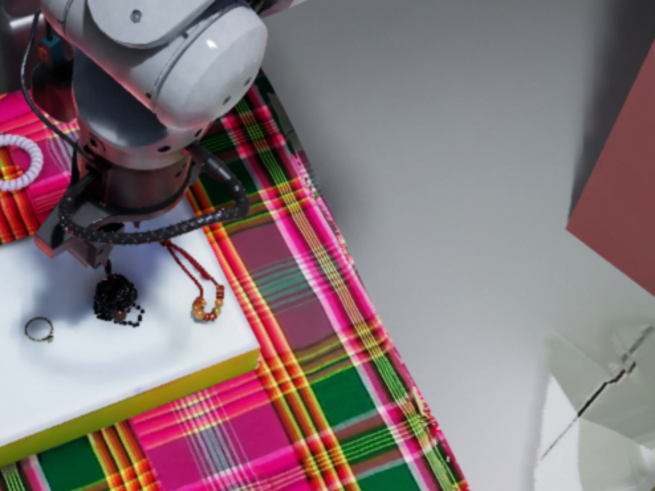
**Which sits further from the lens, the spiral hair tie at <27, 177> or point <215, 44>?**
The spiral hair tie at <27, 177>

**Point <86, 332> is how far from the camera?**
37.8 inches

**Give the depth of point <203, 343> relative to the camera.**
38.0 inches

**Give me the depth of the red cord bracelet at <200, 300>.**
38.2 inches

**Tell me the distance from the camera to the dark beaded accessory at <116, 287>.**
37.8 inches

**How far away does point <131, 1> sit from the point where this was shot?**
25.3 inches

